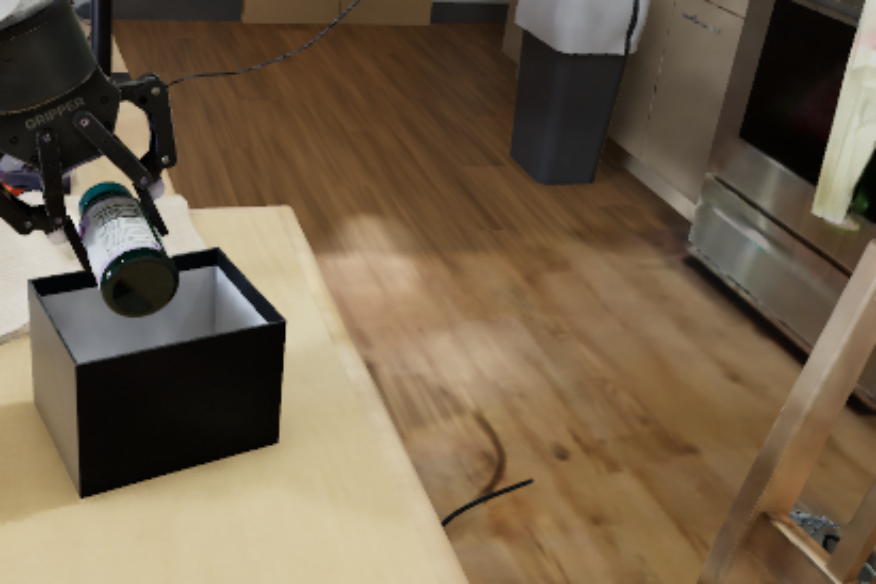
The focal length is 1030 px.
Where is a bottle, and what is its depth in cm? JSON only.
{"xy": [139, 280], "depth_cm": 65.5}
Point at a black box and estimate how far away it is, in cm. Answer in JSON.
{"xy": [109, 412], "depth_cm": 67.9}
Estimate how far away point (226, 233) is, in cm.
107.1
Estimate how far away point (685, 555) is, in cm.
179.8
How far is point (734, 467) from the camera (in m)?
2.029
